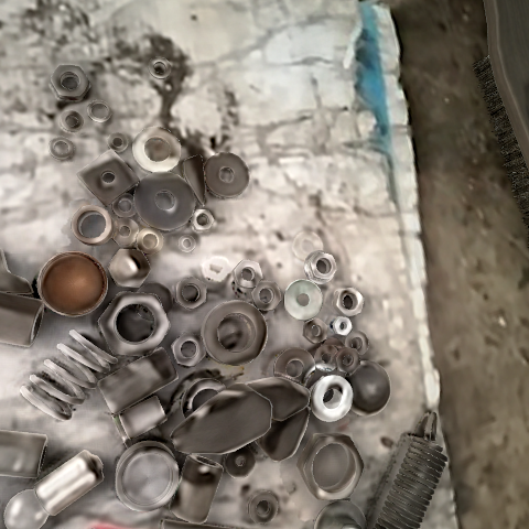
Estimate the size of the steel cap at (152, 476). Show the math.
Real span ≈ 2.3 cm
Endpoints: (115, 476), (179, 476)
Span in the image = 179 - 115 = 64 px
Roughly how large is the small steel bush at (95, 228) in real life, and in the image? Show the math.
Real span ≈ 1.6 cm
Endpoints: (77, 210), (107, 240)
Span in the image = √((107 - 77)² + (240 - 210)²) = 42 px
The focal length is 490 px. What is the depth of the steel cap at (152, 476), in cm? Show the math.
Depth = focal length × real span / span in the image = 490 × 2.3 / 64 = 17.6 cm
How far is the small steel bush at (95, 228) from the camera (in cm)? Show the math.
Depth = focal length × real span / span in the image = 490 × 1.6 / 42 = 18.7 cm
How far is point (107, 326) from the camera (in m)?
0.185
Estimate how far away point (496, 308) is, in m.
0.245
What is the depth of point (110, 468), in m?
0.187
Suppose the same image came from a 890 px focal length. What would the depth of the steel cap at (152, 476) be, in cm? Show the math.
Depth = focal length × real span / span in the image = 890 × 2.3 / 64 = 32.0 cm
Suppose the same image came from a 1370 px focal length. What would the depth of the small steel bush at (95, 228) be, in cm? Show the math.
Depth = focal length × real span / span in the image = 1370 × 1.6 / 42 = 52.2 cm
